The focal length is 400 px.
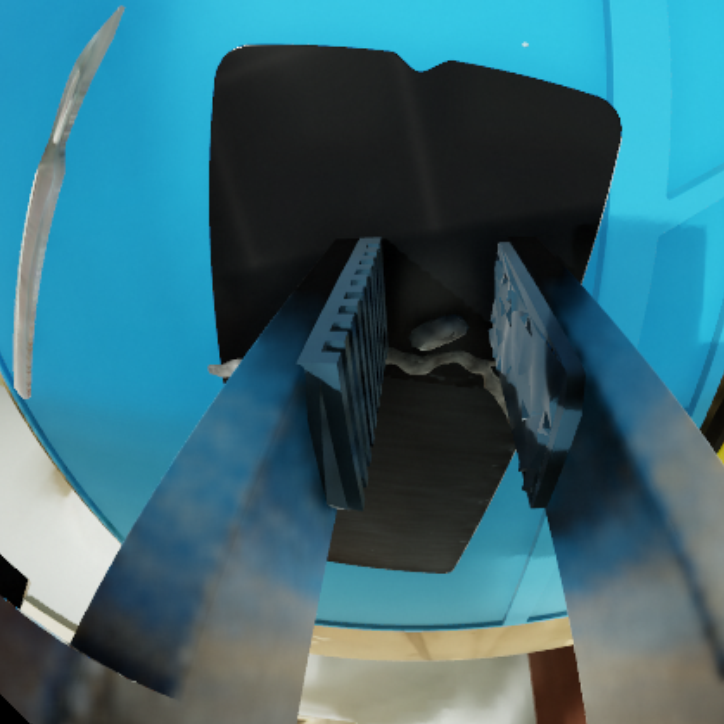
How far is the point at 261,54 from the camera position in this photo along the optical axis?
54 millimetres

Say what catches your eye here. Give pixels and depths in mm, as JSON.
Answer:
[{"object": "silver scalpel", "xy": [26, 315], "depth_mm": 100}]

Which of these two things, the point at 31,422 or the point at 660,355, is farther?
the point at 31,422

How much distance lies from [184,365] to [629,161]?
0.114 m

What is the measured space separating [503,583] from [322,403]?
0.166 metres

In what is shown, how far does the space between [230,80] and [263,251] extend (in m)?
0.034

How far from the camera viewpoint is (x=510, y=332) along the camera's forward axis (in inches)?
2.29

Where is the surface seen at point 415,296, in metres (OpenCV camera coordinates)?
(0.011, -0.013, 0.077)

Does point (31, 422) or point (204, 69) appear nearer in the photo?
point (204, 69)

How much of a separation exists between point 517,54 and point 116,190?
0.090 m

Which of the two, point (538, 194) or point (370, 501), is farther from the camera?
point (370, 501)

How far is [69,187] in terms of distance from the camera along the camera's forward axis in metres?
0.076

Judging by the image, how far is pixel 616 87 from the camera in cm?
4.7

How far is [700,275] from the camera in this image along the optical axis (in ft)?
0.220

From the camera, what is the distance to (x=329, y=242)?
0.239 ft

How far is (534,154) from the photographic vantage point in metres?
0.058

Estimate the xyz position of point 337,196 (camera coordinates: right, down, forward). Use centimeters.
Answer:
(-0.5, -3.0, 6.7)

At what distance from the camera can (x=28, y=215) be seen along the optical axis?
79 mm
